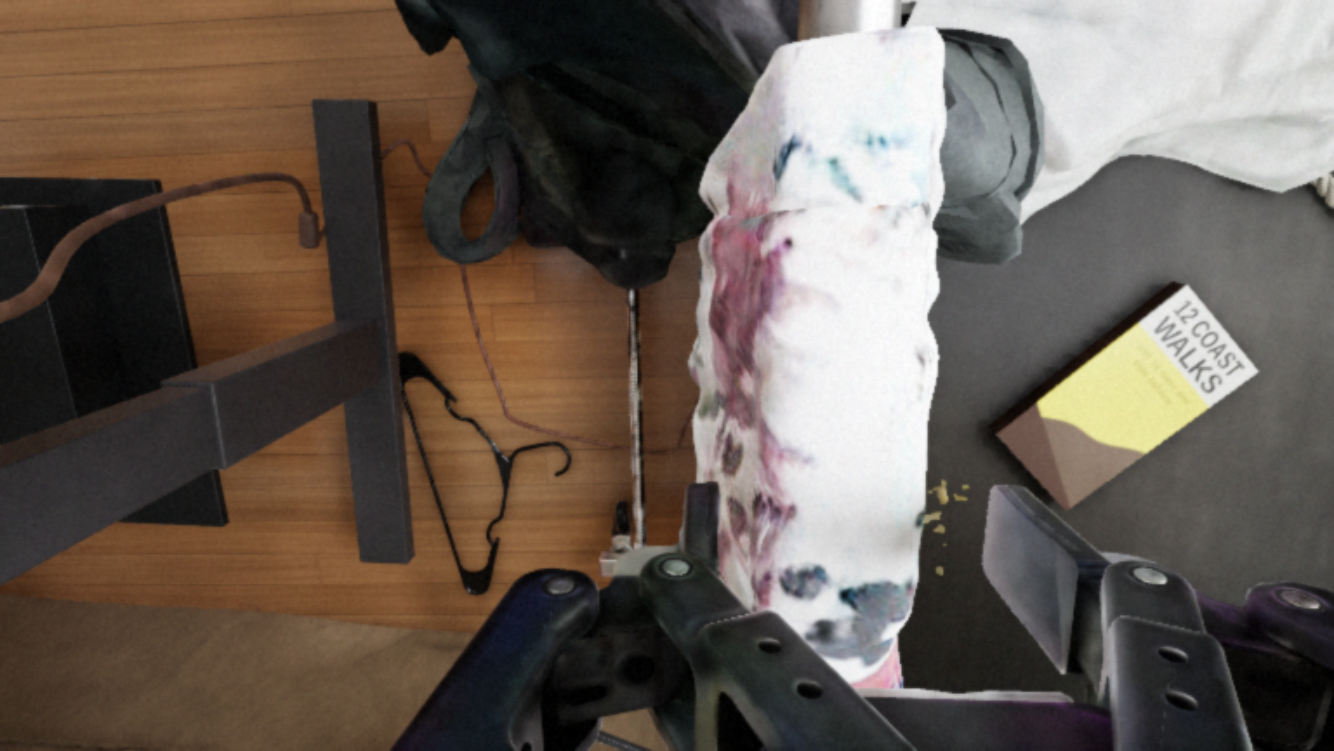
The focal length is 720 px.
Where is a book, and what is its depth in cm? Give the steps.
Pixel: (1116, 416)
Endpoints: (1085, 349), (1158, 443)
Apparent size = √((1158 - 1085)² + (443 - 349)²) = 119 px
Physical size ≈ 9.3 cm
Distance = focal length × physical size / apparent size = 720 × 9.3 / 119 = 56.3 cm
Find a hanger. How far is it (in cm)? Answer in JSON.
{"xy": [412, 369], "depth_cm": 107.7}
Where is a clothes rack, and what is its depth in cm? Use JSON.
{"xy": [624, 532], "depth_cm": 104.3}
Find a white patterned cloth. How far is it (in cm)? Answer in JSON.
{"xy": [843, 261], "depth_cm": 14.8}
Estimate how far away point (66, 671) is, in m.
1.042
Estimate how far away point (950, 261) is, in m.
0.556
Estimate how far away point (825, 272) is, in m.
0.149
